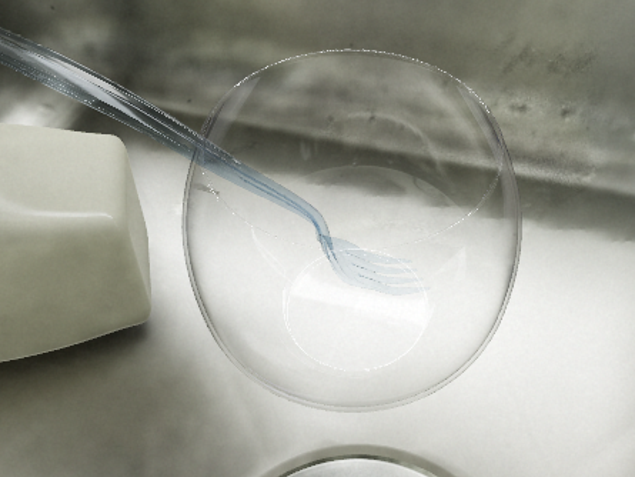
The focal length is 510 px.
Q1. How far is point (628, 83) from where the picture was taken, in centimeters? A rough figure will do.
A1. 26 centimetres

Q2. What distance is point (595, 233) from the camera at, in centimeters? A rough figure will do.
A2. 24 centimetres

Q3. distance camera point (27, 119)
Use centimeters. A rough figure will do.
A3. 32 centimetres

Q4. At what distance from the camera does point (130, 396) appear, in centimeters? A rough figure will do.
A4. 21 centimetres

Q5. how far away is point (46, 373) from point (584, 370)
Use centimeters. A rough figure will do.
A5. 22 centimetres

